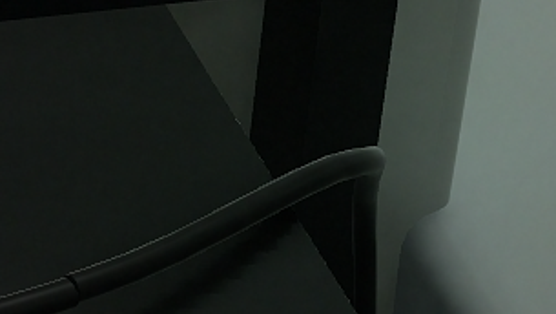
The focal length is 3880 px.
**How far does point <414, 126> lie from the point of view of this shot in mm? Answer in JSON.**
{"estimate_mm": 1185}

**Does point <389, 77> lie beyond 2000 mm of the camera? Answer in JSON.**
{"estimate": false}

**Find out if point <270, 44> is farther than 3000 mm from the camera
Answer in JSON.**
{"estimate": false}

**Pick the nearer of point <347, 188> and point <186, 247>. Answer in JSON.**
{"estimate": "point <186, 247>"}

